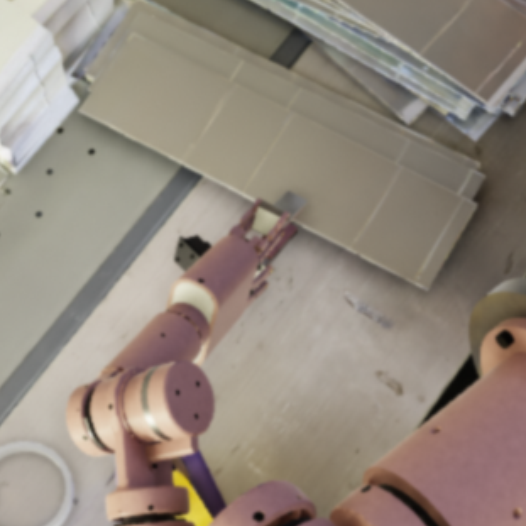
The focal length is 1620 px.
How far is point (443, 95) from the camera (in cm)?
153.6
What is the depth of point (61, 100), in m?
1.54
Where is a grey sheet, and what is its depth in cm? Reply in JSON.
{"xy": [176, 122], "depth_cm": 152.3}
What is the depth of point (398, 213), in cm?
148.6
